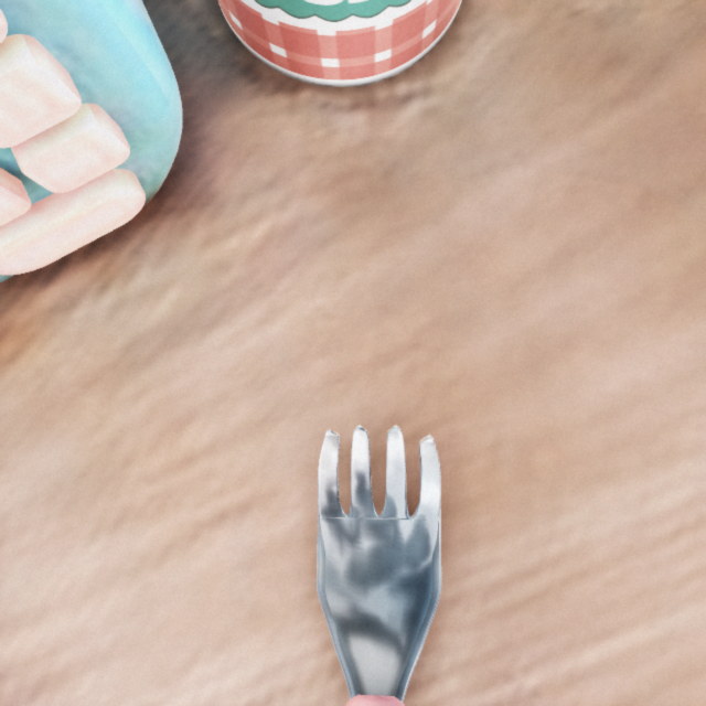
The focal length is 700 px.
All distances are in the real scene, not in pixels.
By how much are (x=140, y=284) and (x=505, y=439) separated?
98 mm

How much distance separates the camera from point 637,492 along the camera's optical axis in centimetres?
16.7

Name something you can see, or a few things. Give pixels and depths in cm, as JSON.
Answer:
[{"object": "utensil", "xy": [383, 558], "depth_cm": 14.4}]

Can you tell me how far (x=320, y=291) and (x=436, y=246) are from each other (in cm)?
3.1

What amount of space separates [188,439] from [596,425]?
9.9 centimetres

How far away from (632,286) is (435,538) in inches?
3.15

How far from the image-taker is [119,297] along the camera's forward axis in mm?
175

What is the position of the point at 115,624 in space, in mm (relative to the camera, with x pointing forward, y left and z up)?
(168, 57, -65)

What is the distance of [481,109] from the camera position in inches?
6.97

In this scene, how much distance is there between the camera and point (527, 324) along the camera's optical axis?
0.17 m

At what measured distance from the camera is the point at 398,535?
0.14 meters

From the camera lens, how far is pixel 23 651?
0.17 meters

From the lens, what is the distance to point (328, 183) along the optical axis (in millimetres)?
176

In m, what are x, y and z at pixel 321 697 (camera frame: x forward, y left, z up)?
(0.165, 0.007, -0.081)

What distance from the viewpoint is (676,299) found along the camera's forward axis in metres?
0.17
